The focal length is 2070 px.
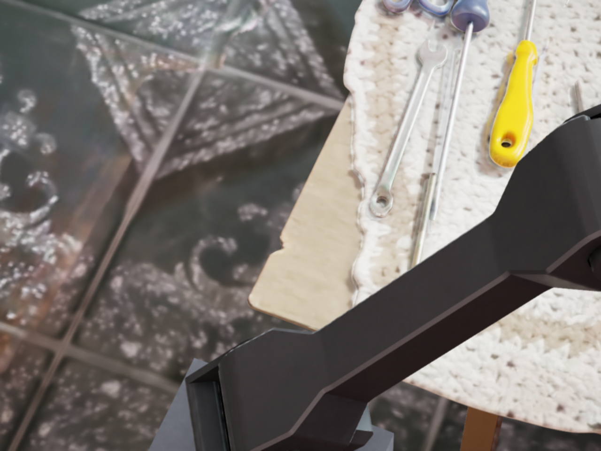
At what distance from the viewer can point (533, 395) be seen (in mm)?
1332

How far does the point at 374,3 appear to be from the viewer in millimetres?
1488

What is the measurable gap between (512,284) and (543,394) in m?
0.265

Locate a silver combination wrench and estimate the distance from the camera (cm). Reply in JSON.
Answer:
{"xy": [426, 73], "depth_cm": 145.1}

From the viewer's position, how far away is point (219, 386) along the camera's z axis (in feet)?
4.129

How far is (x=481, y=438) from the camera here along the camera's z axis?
184.1cm

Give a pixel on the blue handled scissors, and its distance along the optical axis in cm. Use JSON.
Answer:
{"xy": [427, 6], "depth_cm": 147.8}

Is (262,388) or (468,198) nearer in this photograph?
(262,388)

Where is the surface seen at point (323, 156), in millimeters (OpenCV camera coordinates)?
(16, -48, 1429)

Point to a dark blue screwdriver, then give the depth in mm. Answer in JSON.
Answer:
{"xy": [477, 16], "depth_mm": 1451}

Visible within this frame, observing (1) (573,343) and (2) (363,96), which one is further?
(2) (363,96)

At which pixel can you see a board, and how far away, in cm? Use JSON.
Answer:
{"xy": [305, 268], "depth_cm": 138.6}

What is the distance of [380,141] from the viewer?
4.691 feet

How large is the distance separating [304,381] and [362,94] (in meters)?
0.335

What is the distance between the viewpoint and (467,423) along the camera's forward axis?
71.94 inches

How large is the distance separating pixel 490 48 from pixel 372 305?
375 mm

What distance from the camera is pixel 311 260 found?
4.556 ft

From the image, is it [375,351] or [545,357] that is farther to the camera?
[545,357]

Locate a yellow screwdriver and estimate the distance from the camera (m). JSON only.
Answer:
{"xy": [511, 118], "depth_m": 1.416}

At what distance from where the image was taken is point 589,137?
104.3cm

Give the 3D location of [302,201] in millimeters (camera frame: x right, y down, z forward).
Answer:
(1, -16, 1412)

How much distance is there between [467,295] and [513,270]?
34mm
